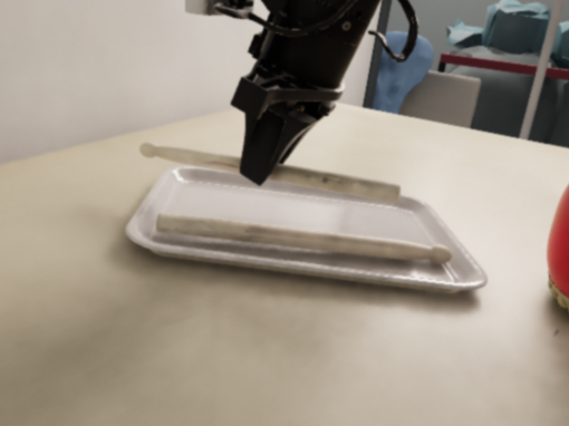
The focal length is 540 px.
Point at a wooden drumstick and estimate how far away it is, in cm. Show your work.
Position in the image: (305, 239)
Edge pixels: (156, 221), (451, 255)
Apparent span = √((451 − 156)² + (255 − 221)²) = 297 px
Actual span ≈ 22.5 cm
Depth = focal length × actual span / apparent span = 540 × 22.5 / 297 = 40.9 cm
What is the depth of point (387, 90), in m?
1.968
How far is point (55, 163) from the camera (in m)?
0.544
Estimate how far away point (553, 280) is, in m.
0.384
